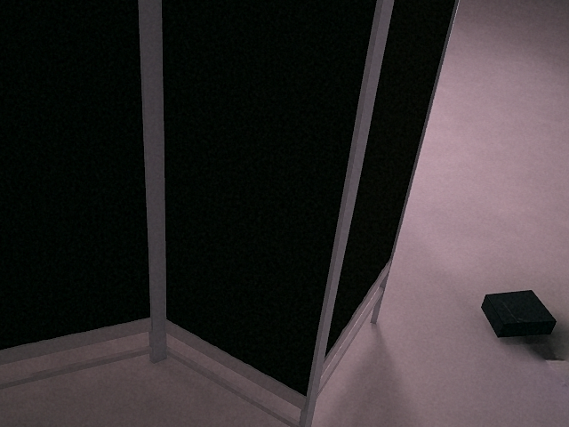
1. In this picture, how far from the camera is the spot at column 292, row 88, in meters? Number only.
0.99
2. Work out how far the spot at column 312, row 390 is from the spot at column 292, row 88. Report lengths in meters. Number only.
0.71
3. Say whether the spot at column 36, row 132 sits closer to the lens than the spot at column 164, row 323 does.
Yes.
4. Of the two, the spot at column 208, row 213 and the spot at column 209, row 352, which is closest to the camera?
spot at column 208, row 213
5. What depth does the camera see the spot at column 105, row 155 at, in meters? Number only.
1.19
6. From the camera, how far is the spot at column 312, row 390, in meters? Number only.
1.32
